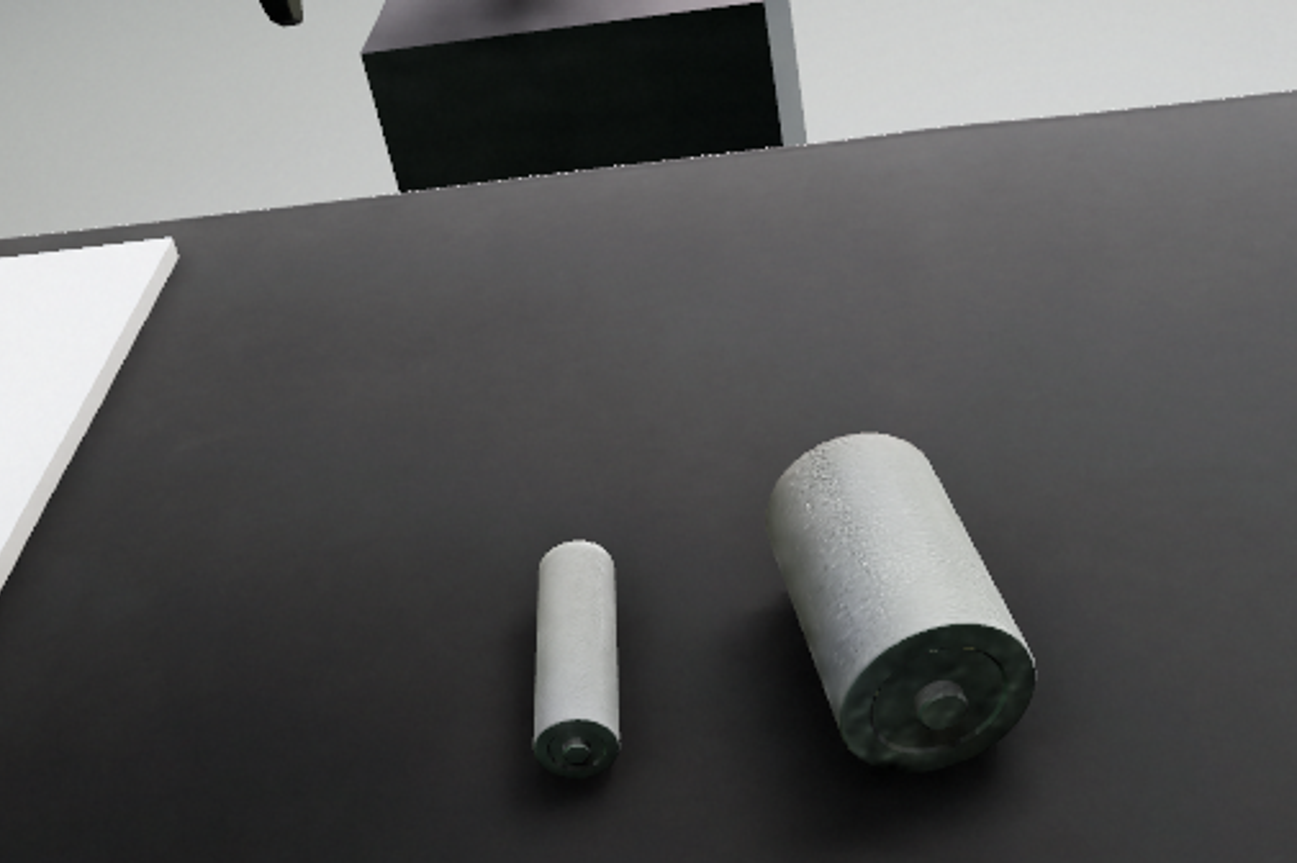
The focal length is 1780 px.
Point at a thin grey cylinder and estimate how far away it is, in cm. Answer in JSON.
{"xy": [589, 725], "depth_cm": 31.2}
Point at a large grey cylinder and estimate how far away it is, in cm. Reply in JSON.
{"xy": [941, 671], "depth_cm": 29.4}
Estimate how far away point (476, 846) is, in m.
0.311
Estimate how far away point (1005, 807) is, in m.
0.298
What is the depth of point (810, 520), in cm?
32.1
